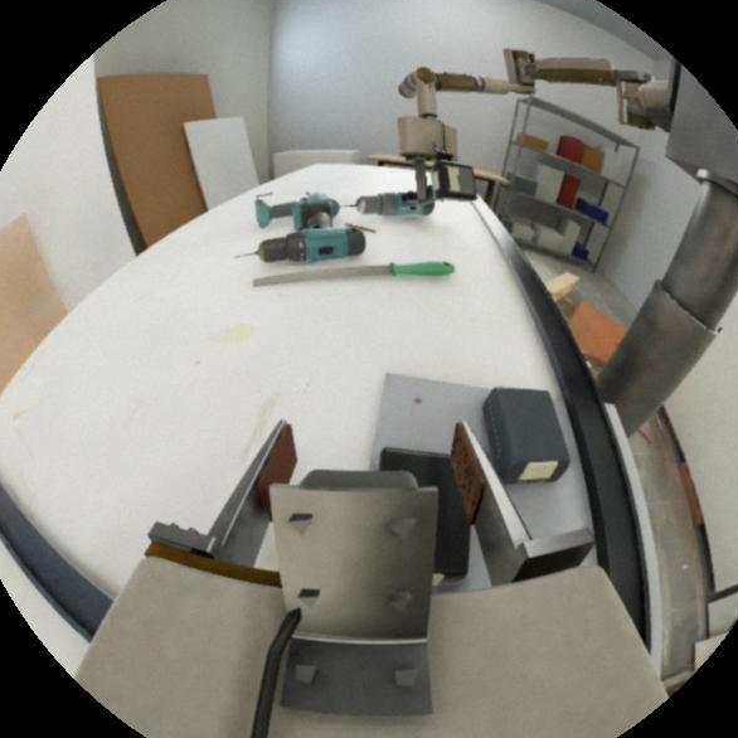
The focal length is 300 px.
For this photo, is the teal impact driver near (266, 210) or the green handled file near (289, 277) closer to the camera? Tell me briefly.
That's the green handled file.
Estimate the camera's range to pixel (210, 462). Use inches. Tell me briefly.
I'd say 8.3 inches.
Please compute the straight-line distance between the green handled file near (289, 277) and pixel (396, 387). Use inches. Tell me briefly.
9.5 inches or so.
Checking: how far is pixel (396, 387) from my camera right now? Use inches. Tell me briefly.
Close to 10.6 inches.
